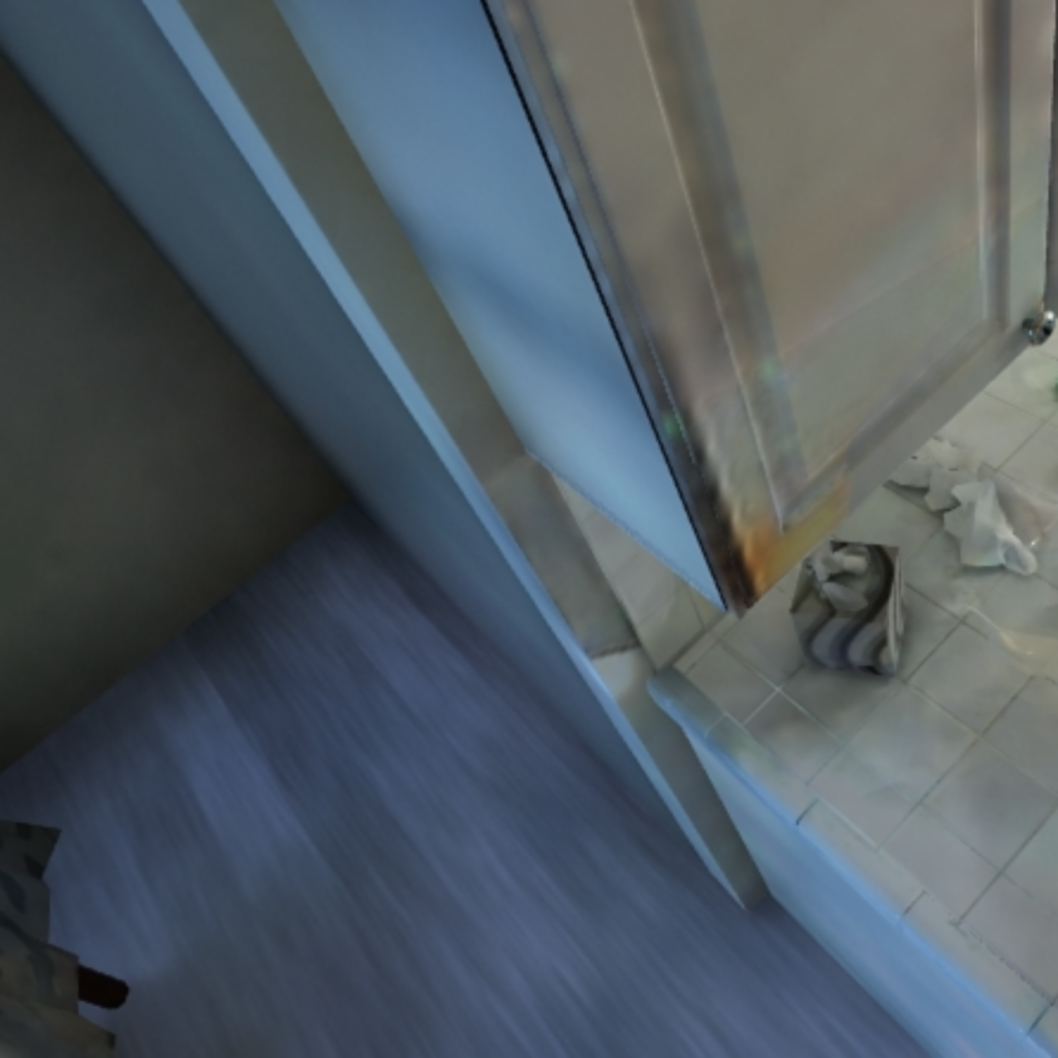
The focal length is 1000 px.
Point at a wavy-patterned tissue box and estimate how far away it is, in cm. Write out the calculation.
Pixel: (873, 655)
Opposite edges: (839, 670), (857, 542)
Size in the image = sqrt((857 - 839)**2 + (670 - 542)**2) = 129 px
Physical size ~ 16.8 cm
Distance from the camera = focal length * physical size / size in the image = 1000 * 16.8 / 129 = 130.2 cm
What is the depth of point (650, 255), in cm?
53.7
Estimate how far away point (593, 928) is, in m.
2.065
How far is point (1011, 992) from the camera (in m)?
1.002
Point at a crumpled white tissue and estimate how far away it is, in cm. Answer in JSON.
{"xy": [983, 507], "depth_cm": 132.0}
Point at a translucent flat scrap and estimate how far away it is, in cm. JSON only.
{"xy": [1023, 655], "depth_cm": 121.6}
